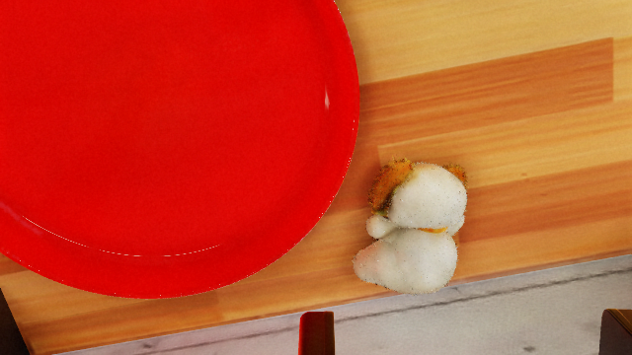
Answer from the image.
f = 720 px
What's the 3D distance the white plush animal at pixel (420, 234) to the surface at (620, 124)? 10.4 cm
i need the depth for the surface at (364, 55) 30.3 cm
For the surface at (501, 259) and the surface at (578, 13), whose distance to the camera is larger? the surface at (501, 259)
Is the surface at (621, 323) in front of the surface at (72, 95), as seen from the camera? yes
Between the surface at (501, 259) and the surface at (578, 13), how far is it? 12.2 cm
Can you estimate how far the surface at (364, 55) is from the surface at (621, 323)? 17.8 cm
